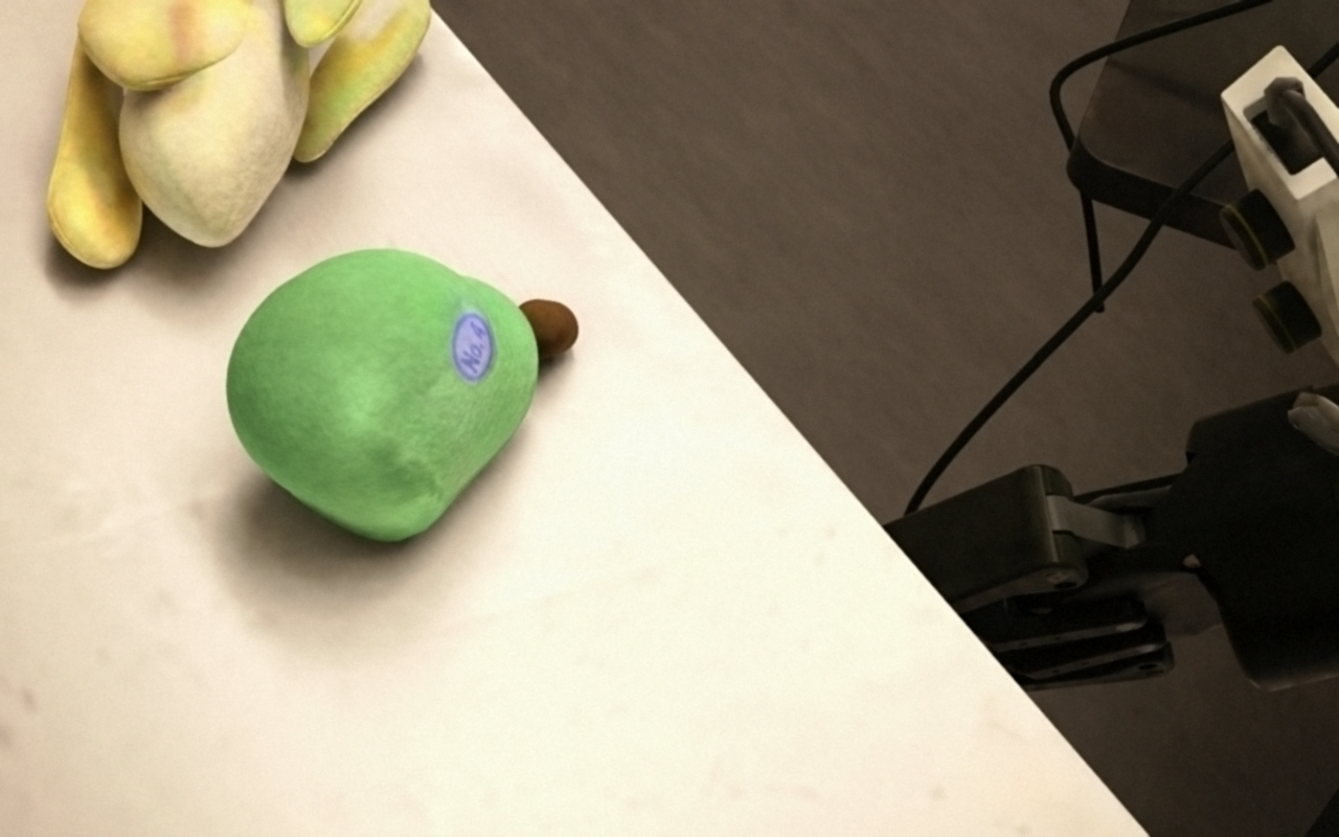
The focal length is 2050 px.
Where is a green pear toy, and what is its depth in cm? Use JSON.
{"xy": [350, 374], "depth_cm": 41.5}
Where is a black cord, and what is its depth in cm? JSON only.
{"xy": [1099, 294], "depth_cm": 78.8}
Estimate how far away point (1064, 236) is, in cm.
189.3
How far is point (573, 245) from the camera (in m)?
0.530
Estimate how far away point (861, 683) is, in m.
0.448
